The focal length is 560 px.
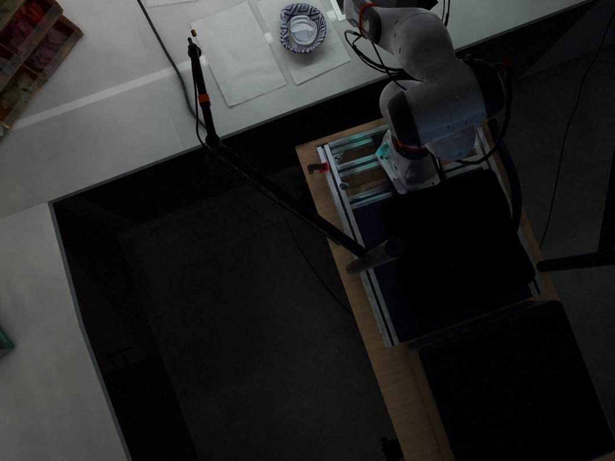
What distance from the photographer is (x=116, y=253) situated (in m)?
2.199

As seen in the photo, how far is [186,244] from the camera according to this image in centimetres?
242.5

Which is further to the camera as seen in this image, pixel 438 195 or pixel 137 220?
pixel 137 220

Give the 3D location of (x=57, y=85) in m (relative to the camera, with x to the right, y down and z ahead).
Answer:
(-0.715, -0.414, 1.611)

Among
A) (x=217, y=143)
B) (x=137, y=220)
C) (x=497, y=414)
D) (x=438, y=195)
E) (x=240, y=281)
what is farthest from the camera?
(x=240, y=281)

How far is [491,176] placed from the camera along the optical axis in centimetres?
156.3

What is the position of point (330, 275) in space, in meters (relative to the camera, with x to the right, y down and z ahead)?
(0.101, 0.198, 2.428)

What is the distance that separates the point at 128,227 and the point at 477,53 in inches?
58.77

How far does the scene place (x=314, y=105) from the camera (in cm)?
170.6

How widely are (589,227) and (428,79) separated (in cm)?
183.7

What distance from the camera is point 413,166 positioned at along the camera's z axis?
62.16 inches

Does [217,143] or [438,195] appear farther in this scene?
[438,195]

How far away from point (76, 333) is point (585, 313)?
2.081 m

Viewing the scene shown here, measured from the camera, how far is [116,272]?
2.104 meters

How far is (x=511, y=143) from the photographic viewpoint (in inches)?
99.65

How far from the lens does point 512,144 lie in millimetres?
2530

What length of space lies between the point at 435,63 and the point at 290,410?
1.748 metres
